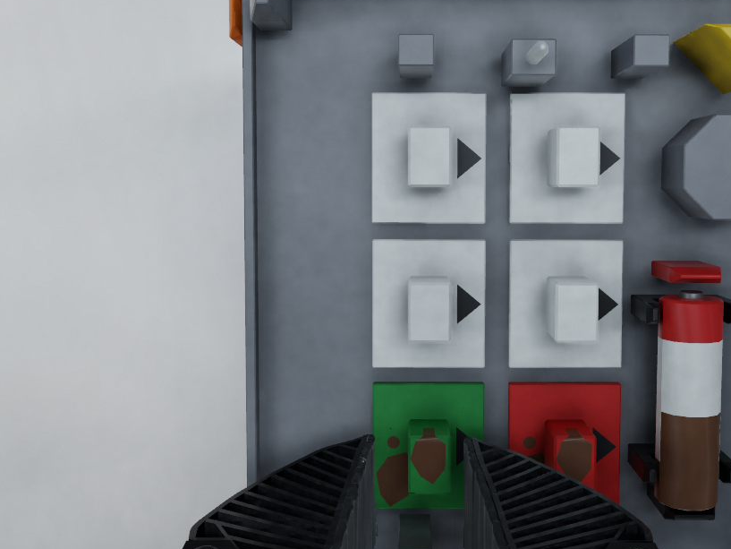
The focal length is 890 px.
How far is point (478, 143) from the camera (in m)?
0.217
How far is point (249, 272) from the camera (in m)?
0.218
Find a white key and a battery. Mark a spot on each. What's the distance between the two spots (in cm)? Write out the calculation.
White key: pixel (411, 277), depth ~ 21.7 cm
Battery: pixel (693, 312), depth ~ 20.0 cm
Difference across the image ~ 6.4 cm
Depth difference = 21.7 - 20.0 = 1.7 cm
Straight-line distance = sqrt(difference across the image**2 + depth difference**2) = sqrt(6.4**2 + 1.7**2) = 6.6 cm
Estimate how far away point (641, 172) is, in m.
0.220
